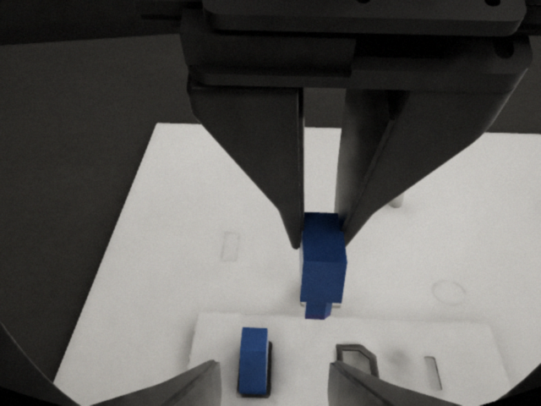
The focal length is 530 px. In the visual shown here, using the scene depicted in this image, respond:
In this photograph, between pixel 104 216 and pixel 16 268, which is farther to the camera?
pixel 104 216

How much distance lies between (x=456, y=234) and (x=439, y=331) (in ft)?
0.23

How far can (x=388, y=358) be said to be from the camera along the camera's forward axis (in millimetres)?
198

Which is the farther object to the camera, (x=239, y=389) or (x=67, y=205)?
(x=67, y=205)

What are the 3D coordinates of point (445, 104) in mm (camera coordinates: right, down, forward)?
(32, -18, 99)

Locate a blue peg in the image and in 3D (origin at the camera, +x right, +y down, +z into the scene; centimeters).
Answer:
(252, 373), at (-0.6, 5.8, 18.2)

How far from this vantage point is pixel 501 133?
34.0 centimetres

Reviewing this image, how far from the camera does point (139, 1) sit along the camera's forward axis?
8.8cm

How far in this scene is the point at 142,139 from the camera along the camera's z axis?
1.122 feet

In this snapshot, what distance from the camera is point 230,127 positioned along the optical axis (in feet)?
0.35

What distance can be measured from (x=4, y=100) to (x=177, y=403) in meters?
0.36

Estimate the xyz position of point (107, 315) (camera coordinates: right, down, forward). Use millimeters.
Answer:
(-68, 47, 223)

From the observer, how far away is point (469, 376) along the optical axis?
19.2 centimetres

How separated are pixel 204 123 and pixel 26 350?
0.523 ft

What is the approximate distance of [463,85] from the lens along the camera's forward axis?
94 mm

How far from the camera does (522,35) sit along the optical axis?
9.4cm

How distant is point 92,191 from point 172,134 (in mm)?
65

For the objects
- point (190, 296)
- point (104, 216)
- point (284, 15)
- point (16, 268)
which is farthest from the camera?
point (104, 216)
